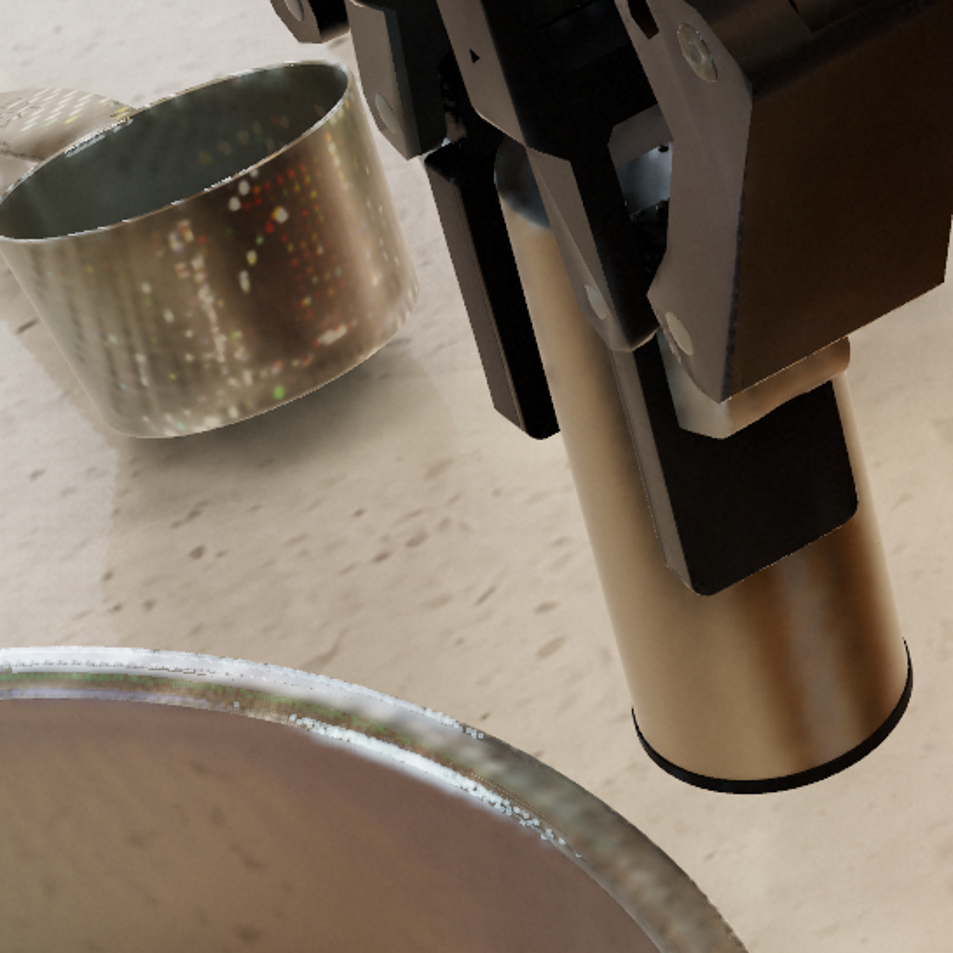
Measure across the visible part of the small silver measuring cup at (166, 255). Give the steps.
True span ≈ 5.2 cm
Edge pixels: (12, 272), (403, 231)
Span in pixels = √((403 − 12)² + (272 − 231)²) = 393 px
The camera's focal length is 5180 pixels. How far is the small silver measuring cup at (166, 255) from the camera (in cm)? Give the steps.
Distance from the camera = focal length × true span / span in pixels = 5180 × 5.2 / 393 = 68.5 cm
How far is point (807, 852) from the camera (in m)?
0.634
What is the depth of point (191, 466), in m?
0.707
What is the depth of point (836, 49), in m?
0.463
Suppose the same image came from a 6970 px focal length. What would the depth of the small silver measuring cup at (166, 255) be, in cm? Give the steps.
Distance from the camera = focal length × true span / span in pixels = 6970 × 5.2 / 393 = 92.2 cm
